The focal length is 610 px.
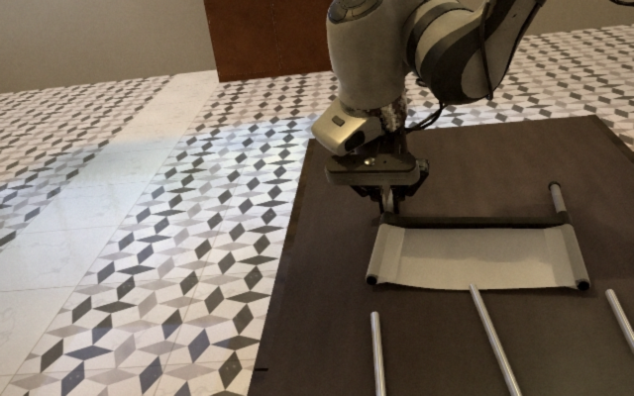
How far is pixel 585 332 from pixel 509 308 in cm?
8.6

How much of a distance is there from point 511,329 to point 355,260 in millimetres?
244

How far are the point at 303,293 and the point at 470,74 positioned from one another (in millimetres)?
344

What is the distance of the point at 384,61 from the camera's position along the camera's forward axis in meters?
0.722

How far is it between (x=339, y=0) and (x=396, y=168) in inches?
8.48

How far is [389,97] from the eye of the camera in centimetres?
76.0

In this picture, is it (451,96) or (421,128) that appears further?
(421,128)

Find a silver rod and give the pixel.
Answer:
(381, 382)

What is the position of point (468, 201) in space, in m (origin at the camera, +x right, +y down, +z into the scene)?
(0.241, 0.006, 0.972)

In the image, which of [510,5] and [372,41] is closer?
[510,5]

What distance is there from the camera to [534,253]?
2.597ft

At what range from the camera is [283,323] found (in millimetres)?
744

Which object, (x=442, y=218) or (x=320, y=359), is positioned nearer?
(x=320, y=359)

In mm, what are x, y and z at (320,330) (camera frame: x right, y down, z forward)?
(4, 157, 723)

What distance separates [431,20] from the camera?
2.295 ft

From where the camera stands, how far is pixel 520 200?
3.129 ft

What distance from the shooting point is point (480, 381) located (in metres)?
0.617

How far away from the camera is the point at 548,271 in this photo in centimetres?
75.3
